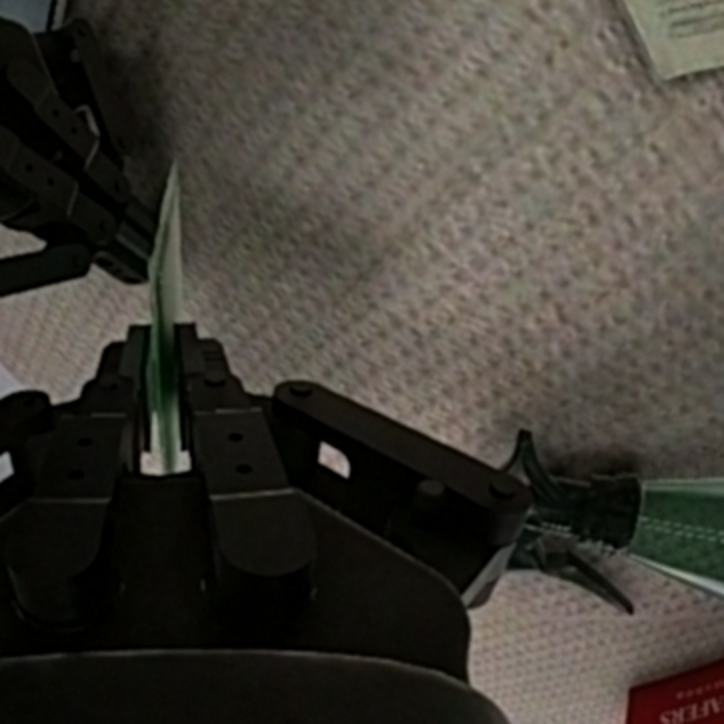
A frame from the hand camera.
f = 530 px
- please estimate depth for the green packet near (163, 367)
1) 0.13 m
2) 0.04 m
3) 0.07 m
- 1
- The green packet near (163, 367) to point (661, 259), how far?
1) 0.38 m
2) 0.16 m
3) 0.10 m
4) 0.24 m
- 2
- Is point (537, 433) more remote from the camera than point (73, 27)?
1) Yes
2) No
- 1
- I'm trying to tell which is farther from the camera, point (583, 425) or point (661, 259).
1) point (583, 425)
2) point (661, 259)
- 1
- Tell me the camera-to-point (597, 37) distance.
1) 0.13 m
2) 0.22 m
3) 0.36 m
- 1
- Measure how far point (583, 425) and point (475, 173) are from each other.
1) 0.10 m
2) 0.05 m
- 1
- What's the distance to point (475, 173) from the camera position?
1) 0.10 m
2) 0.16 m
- 2
